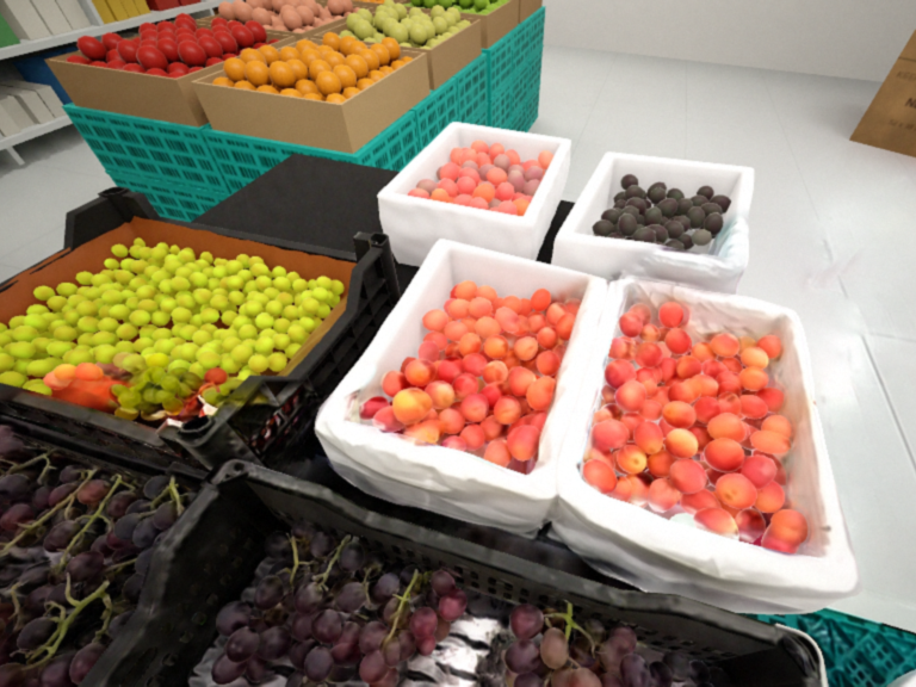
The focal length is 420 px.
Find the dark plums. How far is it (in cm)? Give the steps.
Pixel: (636, 216)
Endpoints: (614, 204), (723, 221)
Span in pixels = √((723 - 614)² + (221 - 204)²) = 110 px
True span ≈ 21.0 cm
Depth = focal length · true span / span in pixels = 420 · 21.0 / 110 = 80.2 cm
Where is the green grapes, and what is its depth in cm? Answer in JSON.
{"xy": [93, 358], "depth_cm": 61.1}
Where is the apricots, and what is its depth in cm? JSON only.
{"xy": [508, 391], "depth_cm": 57.1}
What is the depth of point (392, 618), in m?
0.378
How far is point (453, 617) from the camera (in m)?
0.396
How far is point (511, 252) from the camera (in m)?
0.731
